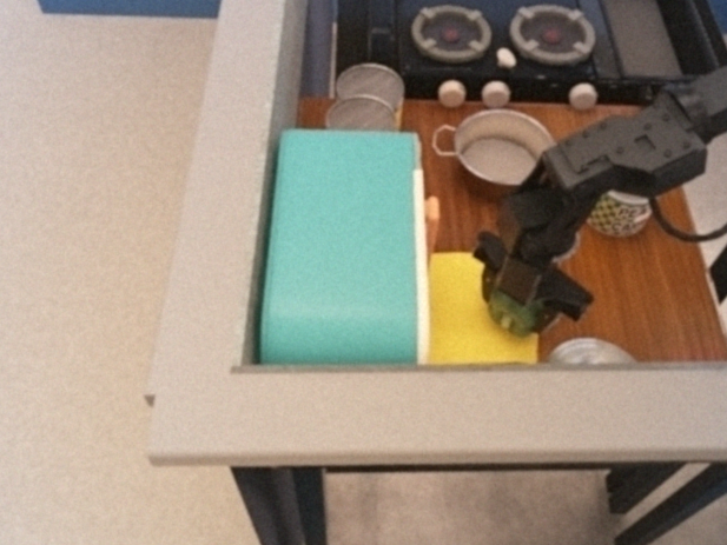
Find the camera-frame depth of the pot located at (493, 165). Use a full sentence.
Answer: The estimated depth of the pot located at (493, 165) from the camera is 737 millimeters.
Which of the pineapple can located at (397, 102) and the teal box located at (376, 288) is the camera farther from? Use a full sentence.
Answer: Comparing the teal box located at (376, 288) and the pineapple can located at (397, 102), the more distant object is the pineapple can.
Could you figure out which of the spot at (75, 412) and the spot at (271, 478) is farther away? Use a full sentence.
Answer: Measured from the camera, the farther of the spot at (75, 412) and the spot at (271, 478) is the spot at (75, 412).
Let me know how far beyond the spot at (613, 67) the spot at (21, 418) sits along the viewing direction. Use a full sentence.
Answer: Compared with the spot at (613, 67), the spot at (21, 418) is farther from the lens by 512 millimeters.
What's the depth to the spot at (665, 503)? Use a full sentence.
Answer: Looking through the camera, the spot at (665, 503) is about 1019 millimeters away.
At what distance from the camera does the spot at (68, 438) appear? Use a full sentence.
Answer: The spot at (68, 438) has a depth from the camera of 1286 millimeters.
